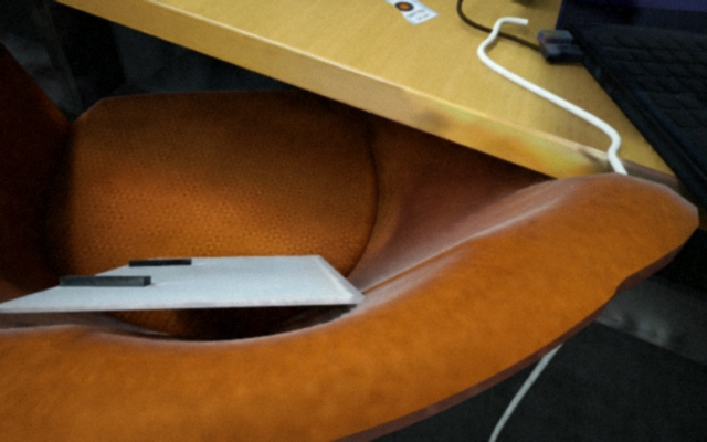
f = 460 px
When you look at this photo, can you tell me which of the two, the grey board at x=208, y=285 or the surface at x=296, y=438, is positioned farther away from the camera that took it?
the grey board at x=208, y=285
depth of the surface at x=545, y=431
914 mm
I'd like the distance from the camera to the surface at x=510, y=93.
307 mm
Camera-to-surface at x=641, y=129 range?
292 mm
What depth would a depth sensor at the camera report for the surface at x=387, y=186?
652 mm
